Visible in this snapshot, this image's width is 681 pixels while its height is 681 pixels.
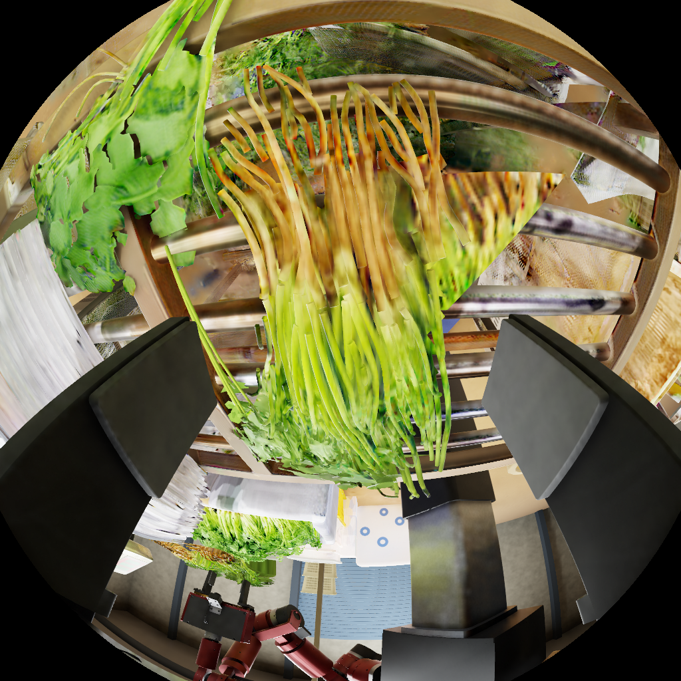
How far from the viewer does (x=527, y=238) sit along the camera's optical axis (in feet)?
1.860

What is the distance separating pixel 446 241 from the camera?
119 mm

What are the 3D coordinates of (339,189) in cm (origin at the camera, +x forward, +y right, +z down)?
(10.4, 0.0, -6.8)

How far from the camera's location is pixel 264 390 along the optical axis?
0.193 meters

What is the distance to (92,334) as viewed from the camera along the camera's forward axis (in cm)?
17.3

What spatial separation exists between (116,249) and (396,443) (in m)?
0.217

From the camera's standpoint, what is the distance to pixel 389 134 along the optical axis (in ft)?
0.275

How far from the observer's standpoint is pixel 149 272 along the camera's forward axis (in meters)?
0.127

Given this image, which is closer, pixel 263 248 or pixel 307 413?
pixel 263 248

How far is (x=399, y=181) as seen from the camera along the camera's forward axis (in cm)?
10.3

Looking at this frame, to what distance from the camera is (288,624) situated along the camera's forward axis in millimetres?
349

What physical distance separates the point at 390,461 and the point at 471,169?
3.066ft

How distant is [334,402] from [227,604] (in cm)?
61.6

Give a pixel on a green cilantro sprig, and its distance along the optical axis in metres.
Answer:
[233, 387], 0.195 metres

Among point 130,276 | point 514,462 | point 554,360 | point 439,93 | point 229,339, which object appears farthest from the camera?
point 229,339

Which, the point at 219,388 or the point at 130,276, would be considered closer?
the point at 130,276

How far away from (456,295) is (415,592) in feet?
1.858

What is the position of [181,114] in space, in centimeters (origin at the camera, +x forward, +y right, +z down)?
(7.2, -7.3, -10.3)
